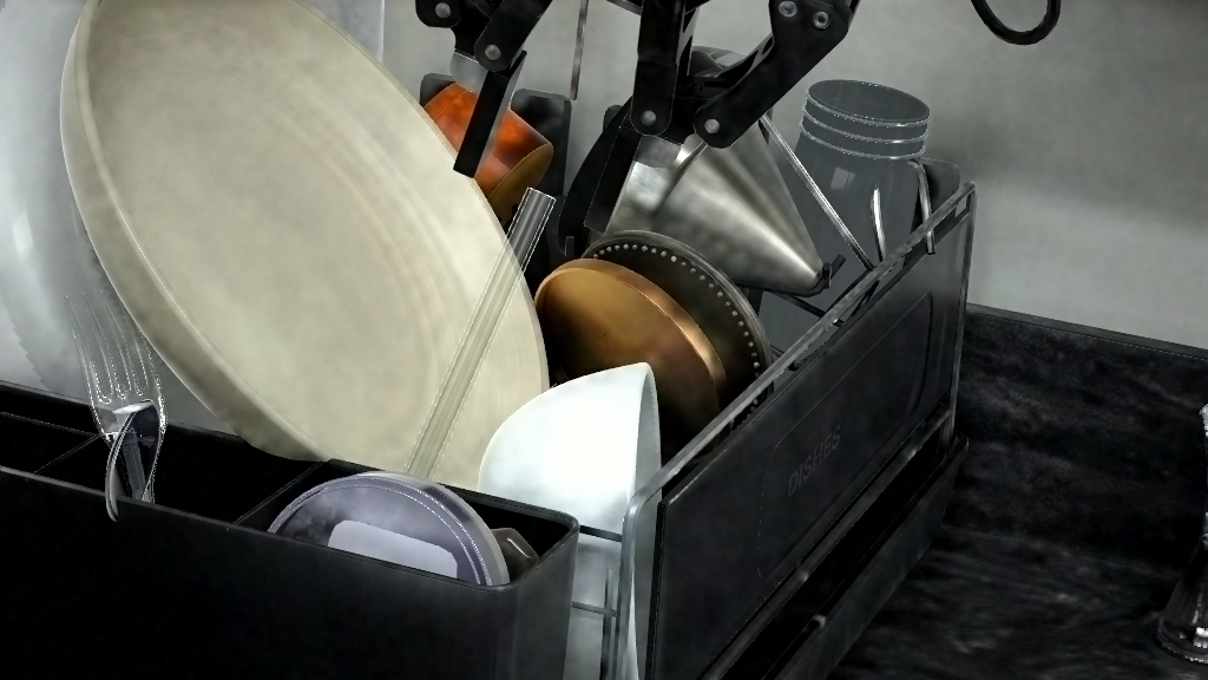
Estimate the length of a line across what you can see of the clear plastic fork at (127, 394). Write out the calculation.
Actual span ≈ 2.5 cm
Opposite edges: (88, 404), (161, 386)
Span in the image = √((161 - 88)² + (404 - 386)²) = 75 px
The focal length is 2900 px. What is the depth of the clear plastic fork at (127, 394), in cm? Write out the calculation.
Depth = focal length · actual span / span in the image = 2900 · 2.5 / 75 = 96.7 cm
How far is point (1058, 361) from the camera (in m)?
1.262
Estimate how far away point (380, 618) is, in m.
0.867
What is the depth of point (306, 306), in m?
1.021
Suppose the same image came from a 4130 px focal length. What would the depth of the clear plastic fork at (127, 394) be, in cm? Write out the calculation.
Depth = focal length · actual span / span in the image = 4130 · 2.5 / 75 = 137.7 cm
